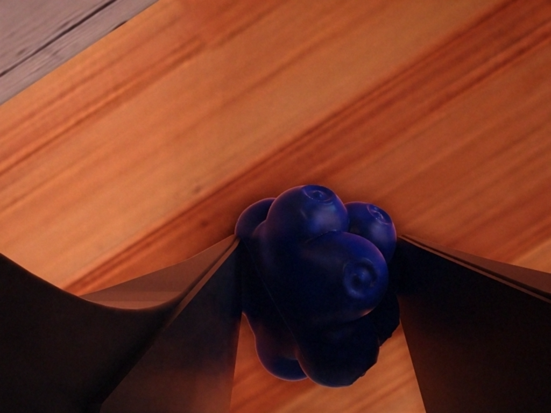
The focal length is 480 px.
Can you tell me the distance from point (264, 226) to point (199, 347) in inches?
1.72

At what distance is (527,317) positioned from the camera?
60 millimetres

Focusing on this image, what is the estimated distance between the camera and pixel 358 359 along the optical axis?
9.2 cm

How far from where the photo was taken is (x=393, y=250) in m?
0.10

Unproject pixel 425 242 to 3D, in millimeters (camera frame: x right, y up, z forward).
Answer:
(32, -8, 102)

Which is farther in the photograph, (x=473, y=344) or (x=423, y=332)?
(x=423, y=332)

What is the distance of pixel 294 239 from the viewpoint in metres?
0.10

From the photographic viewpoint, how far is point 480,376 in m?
0.07

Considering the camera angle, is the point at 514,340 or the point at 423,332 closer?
the point at 514,340

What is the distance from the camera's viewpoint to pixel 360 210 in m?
0.10

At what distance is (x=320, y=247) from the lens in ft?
0.30

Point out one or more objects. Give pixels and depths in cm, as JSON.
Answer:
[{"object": "blue fruit", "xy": [317, 242], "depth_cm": 9.2}]

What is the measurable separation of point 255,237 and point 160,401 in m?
0.06

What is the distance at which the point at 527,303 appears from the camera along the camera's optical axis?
60 mm

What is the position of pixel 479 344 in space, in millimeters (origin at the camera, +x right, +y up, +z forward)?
(31, -21, 74)

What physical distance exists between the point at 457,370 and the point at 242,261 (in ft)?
0.17

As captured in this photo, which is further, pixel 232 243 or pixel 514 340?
pixel 232 243
